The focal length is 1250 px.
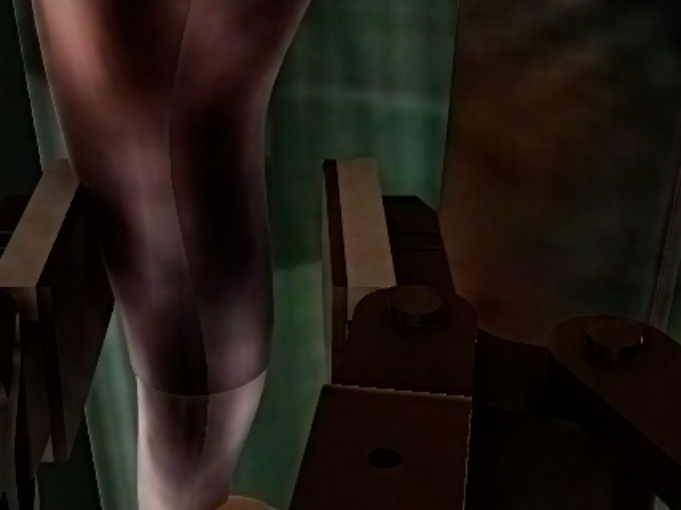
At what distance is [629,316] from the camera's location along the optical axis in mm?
276

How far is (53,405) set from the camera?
0.135 m

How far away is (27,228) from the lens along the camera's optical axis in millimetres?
140

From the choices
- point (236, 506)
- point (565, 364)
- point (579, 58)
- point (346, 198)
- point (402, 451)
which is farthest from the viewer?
point (579, 58)

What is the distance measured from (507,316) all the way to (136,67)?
0.172 metres

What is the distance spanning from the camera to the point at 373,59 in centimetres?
30.9

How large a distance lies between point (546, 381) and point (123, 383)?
0.188 metres

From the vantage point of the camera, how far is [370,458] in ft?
0.309

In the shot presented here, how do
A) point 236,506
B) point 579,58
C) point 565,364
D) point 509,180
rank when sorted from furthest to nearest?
point 509,180 > point 579,58 > point 236,506 > point 565,364

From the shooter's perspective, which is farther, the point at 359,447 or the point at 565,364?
the point at 565,364

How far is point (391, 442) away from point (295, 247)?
0.247 meters

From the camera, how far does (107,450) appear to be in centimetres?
30.4

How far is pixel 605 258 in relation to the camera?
0.273m

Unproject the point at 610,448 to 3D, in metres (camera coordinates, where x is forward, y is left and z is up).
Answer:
(0.110, -0.023, -0.017)

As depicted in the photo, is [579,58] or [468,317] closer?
[468,317]

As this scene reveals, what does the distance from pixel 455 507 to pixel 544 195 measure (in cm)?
19.1

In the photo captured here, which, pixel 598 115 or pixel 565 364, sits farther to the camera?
pixel 598 115

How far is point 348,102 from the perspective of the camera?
0.318 meters

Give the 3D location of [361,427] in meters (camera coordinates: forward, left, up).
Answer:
(0.097, -0.002, -0.013)

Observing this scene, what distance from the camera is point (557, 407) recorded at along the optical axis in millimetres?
117

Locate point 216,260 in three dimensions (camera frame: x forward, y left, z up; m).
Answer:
(0.152, 0.015, -0.001)

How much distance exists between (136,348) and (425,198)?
167mm

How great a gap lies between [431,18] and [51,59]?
0.168m
